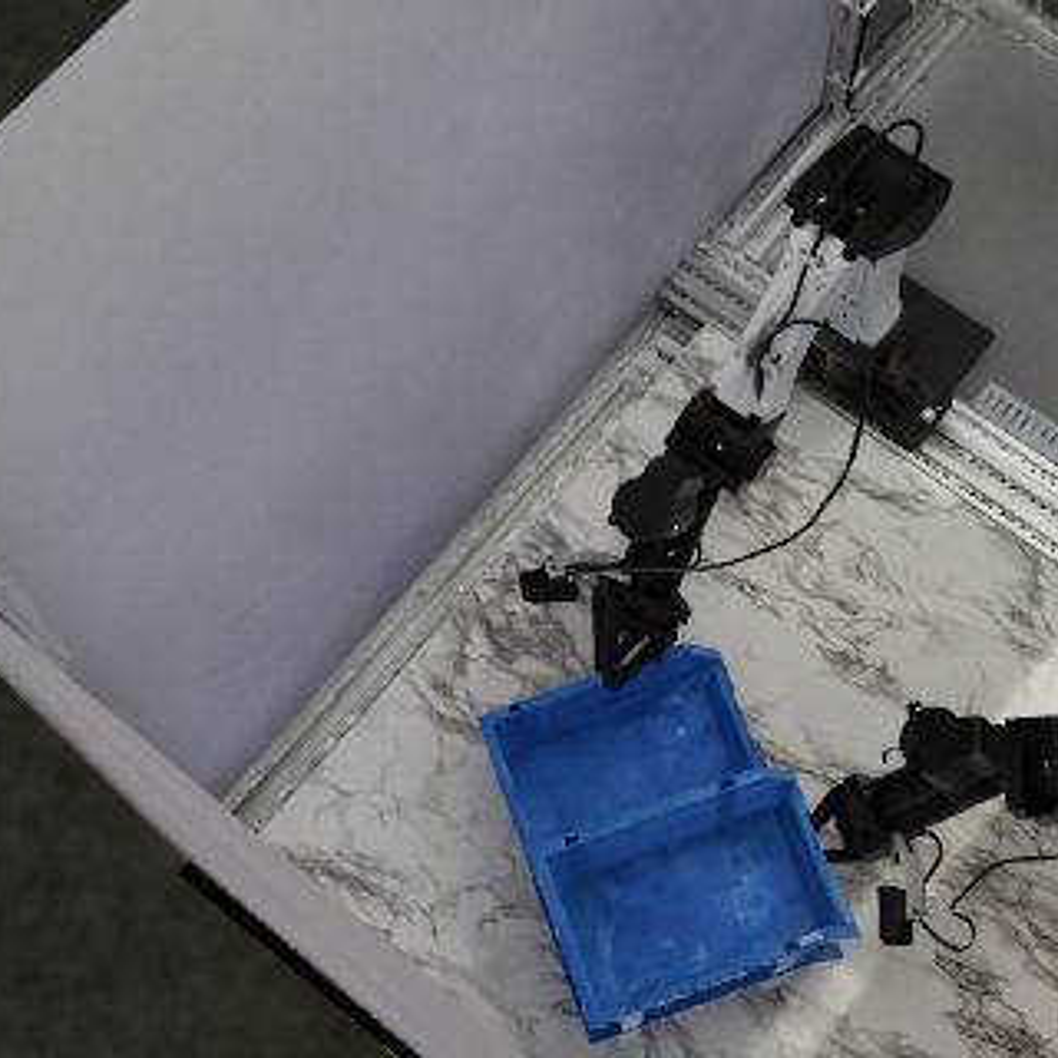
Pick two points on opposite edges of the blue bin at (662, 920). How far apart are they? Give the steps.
Actual span ≈ 15.3 cm
Edges: (658, 800), (725, 981)
Span in the image = sqrt((725 - 658)^2 + (981 - 800)^2) = 193 px
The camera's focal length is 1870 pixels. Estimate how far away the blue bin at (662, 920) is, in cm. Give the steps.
Depth = focal length * actual span / span in the image = 1870 * 15.3 / 193 = 148.2 cm
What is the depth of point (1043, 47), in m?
2.086
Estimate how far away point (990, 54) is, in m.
2.077
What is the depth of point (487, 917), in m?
1.723
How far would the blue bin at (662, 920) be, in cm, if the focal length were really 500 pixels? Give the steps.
Depth = focal length * actual span / span in the image = 500 * 15.3 / 193 = 39.6 cm
